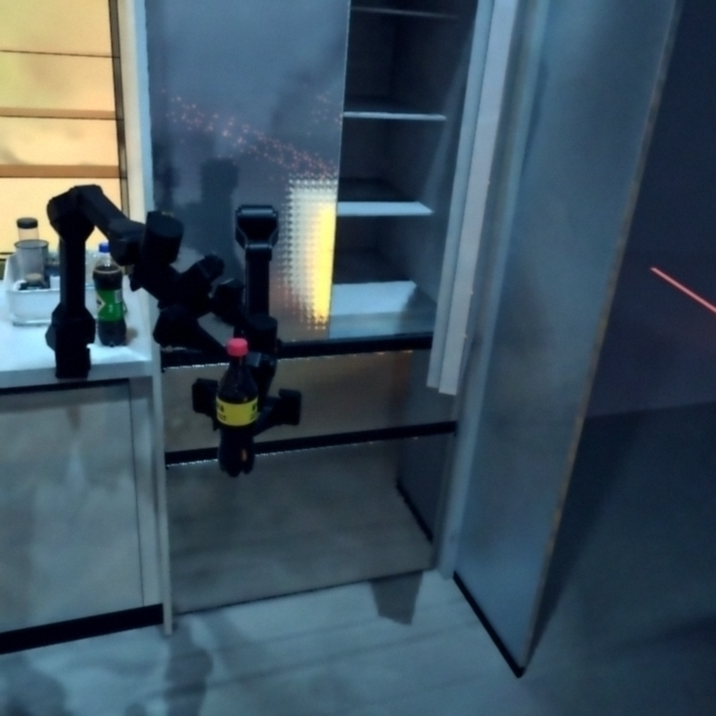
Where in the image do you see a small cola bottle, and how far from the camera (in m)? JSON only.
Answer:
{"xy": [237, 453], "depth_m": 1.197}

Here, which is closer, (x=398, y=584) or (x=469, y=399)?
(x=469, y=399)

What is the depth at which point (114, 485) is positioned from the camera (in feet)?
5.812

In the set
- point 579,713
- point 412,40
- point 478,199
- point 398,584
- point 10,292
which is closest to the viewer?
point 478,199

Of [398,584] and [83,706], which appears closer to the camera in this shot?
[83,706]

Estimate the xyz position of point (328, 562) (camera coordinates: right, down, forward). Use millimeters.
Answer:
(-87, 605, 2161)

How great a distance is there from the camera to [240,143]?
5.113ft

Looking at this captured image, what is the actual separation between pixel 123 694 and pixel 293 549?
0.563 metres

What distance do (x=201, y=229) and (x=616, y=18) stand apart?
0.942 m

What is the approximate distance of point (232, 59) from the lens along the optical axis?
1.482 metres

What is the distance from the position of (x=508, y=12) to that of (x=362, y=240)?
3.931ft

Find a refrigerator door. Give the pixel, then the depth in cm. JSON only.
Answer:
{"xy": [465, 250], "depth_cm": 147.8}

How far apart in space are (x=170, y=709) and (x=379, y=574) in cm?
72.8

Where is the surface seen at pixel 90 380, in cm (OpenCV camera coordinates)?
(-60.6, 5.2, 165.8)

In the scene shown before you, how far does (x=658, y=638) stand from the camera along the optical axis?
6.976ft

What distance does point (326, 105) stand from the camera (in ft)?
5.192

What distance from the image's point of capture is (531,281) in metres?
1.742

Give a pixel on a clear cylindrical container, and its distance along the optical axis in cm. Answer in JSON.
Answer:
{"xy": [30, 252], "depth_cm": 182.1}

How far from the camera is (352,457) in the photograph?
2.020m

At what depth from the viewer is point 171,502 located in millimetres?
1893
